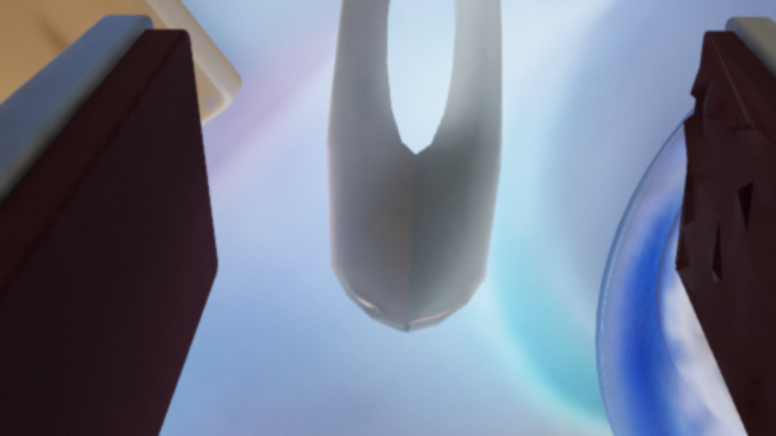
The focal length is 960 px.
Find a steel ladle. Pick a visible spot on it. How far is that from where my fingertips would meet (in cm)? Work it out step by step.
Where the fingertips would meet: at (443, 153), depth: about 7.8 cm
Steel ladle: at (405, 277), depth: about 7.8 cm
Forward = object depth - fingertip depth = 7.8 - 7.8 = 0.0 cm
Right of the fingertips: about -0.3 cm
Down from the fingertips: about 1.0 cm
Distance = sqrt(forward^2 + right^2 + down^2) = sqrt(0.0^2 + (-0.3)^2 + 1.0^2) = 1.0 cm
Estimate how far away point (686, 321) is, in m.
0.258
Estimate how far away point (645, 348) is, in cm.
26.0
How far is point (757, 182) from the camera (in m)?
0.062
